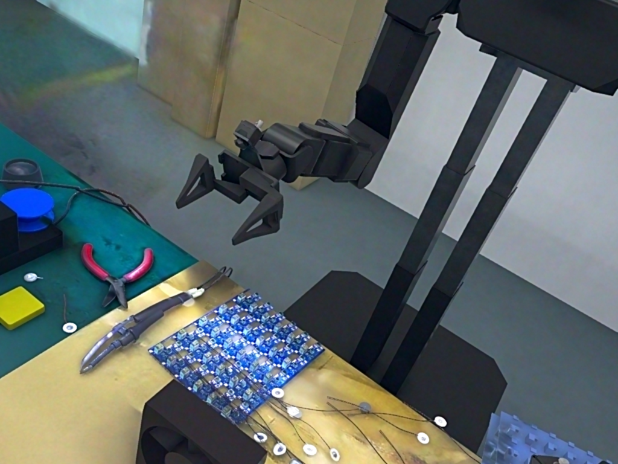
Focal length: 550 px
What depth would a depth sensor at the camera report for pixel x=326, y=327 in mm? approximately 1533 mm
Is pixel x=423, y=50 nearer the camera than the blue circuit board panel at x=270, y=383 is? no
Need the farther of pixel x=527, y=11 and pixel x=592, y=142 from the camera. pixel x=592, y=142
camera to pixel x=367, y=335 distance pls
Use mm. approximately 1379 mm
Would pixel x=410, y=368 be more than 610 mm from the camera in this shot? yes
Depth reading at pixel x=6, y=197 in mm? approximately 787 mm
